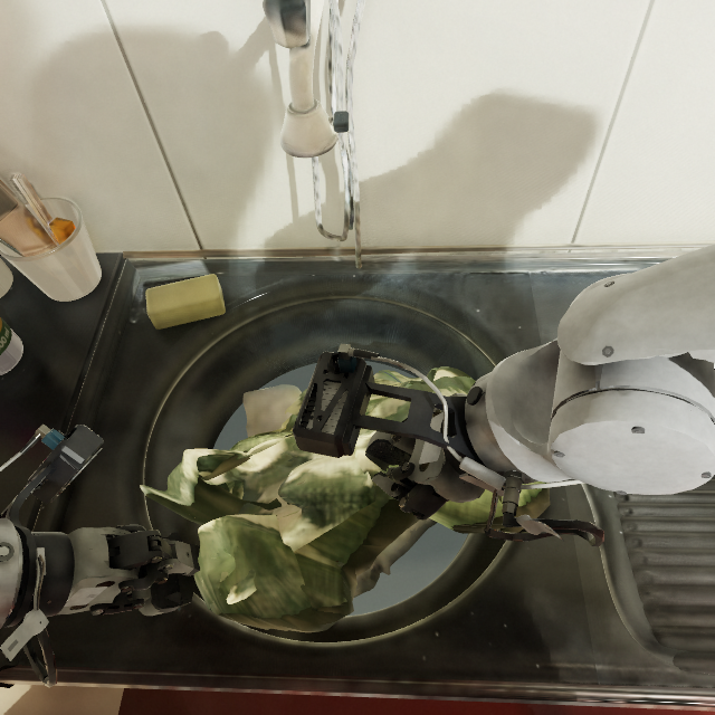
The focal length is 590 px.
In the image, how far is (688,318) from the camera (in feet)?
0.82

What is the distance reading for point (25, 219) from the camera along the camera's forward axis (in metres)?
0.70

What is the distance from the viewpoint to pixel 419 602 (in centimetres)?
62.0

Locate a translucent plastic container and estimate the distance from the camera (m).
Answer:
(74, 275), 0.715 m

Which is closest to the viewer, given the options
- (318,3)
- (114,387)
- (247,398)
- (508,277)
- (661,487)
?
(661,487)

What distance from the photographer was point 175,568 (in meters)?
0.47

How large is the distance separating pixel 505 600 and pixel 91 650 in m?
0.38

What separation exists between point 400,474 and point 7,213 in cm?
56.9

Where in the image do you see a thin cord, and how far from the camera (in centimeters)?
[346, 172], 61.9 centimeters

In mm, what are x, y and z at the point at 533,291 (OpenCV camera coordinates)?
(222, -84, 744)

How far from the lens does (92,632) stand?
55.0cm

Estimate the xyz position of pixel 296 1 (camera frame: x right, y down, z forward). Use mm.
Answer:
(-38, -220, 364)

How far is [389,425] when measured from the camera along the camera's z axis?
371 mm

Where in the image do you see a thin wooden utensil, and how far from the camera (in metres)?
(18, 179), 0.649 metres

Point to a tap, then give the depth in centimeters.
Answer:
(312, 140), 42.2 centimeters

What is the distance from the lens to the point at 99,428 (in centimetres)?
67.2

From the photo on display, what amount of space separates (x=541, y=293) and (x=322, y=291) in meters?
0.28

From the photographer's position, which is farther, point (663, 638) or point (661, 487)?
point (663, 638)

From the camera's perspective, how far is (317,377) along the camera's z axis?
15.47 inches

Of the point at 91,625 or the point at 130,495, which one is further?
the point at 130,495

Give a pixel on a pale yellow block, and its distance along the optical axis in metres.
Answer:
[162, 314], 0.724 metres

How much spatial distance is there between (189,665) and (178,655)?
0.56 inches
